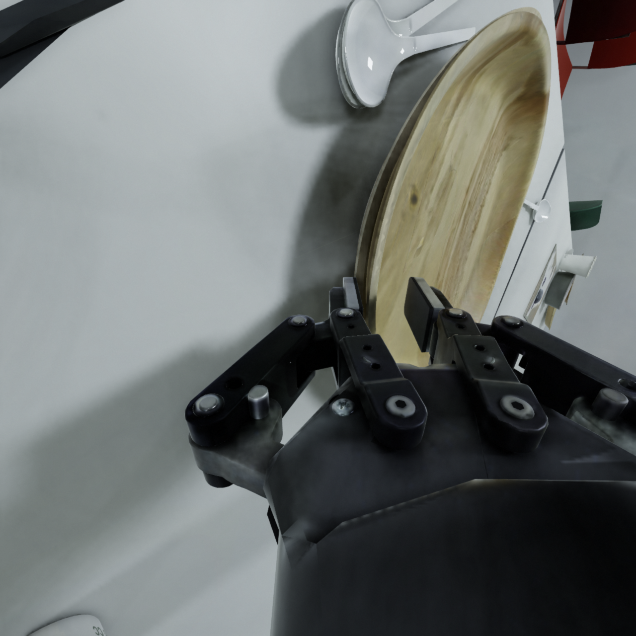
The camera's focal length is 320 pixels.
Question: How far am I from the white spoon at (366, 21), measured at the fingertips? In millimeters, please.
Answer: 118 mm

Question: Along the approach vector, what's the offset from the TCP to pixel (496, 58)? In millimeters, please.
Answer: 79 mm

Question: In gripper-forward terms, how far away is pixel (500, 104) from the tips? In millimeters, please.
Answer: 121 mm

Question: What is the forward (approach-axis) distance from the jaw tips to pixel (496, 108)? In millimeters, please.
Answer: 119 mm

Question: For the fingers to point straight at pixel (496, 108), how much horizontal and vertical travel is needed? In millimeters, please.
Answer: Right 93 mm and up 89 mm

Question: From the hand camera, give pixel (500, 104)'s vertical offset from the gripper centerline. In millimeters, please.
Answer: Up 92 mm

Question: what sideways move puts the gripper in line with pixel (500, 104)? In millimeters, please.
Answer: Right 95 mm

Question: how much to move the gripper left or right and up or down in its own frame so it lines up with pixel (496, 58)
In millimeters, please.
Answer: Right 68 mm and up 110 mm

